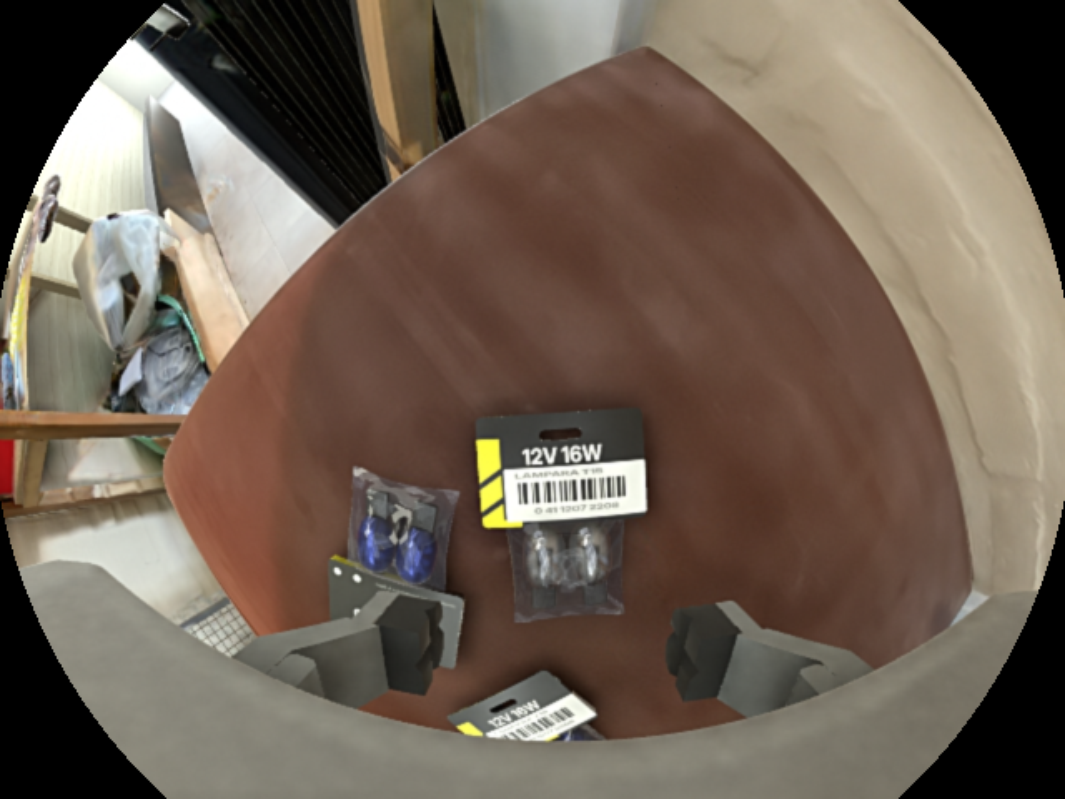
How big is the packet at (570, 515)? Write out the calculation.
True size: about 5.8 cm
Opposite edges: (482, 521), (647, 510)
Size in pixels = sqrt((647 - 482)^2 + (521 - 510)^2) = 165 px
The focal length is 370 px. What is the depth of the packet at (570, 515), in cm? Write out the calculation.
Distance = focal length * true size / size in pixels = 370 * 5.8 / 165 = 13.0 cm
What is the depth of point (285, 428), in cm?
13.9
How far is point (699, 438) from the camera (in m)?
0.134
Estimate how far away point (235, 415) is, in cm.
14.0
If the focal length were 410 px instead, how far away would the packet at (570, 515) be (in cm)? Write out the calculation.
Distance = focal length * true size / size in pixels = 410 * 5.8 / 165 = 14.4 cm
